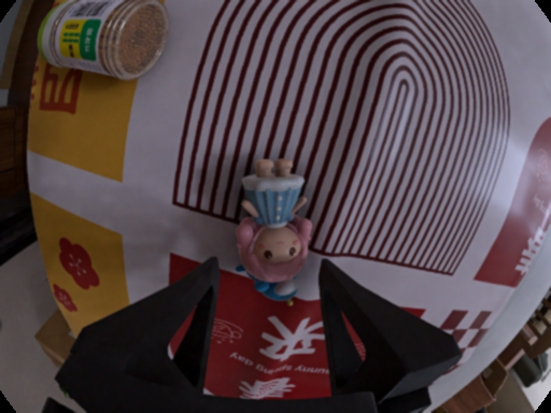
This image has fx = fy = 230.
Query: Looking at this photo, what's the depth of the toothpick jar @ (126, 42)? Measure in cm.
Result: Its depth is about 6.4 centimeters.
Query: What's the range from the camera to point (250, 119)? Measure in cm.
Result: Roughly 10.8 centimeters.
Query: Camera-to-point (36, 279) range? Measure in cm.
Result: Maybe 66.5 centimeters.
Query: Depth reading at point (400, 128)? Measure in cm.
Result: 10.4 centimeters.
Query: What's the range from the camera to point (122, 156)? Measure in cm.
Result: Looks like 11.4 centimeters.
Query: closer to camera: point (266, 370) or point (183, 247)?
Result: That's point (183, 247).
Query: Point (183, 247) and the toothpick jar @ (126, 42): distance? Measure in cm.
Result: Somewhere around 11.8 centimeters.
